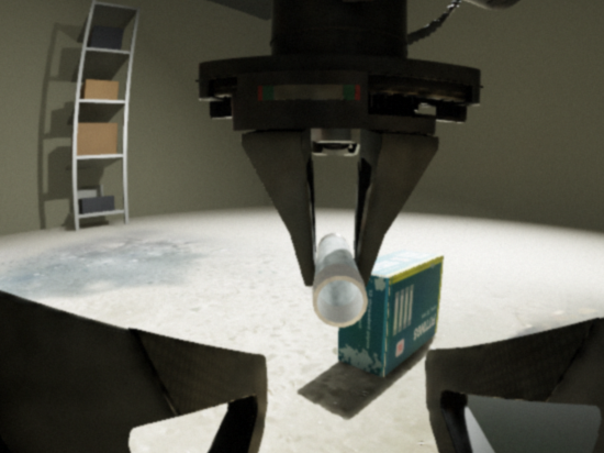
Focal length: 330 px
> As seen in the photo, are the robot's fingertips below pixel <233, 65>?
Yes.
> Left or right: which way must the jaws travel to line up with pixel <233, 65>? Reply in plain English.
Left, I think.
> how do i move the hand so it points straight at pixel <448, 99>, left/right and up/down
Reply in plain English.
Move 0.04 m to the right and 0.09 m up.
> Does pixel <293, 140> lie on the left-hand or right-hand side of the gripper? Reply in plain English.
Left, that's it.
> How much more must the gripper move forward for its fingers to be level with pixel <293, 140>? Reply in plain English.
Close to 0.02 m.
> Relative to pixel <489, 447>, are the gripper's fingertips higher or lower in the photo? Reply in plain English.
In the photo, the gripper's fingertips appear higher than pixel <489, 447>.
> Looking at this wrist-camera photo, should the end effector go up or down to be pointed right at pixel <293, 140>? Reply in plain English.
Nudge it up.
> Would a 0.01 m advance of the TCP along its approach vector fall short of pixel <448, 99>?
yes
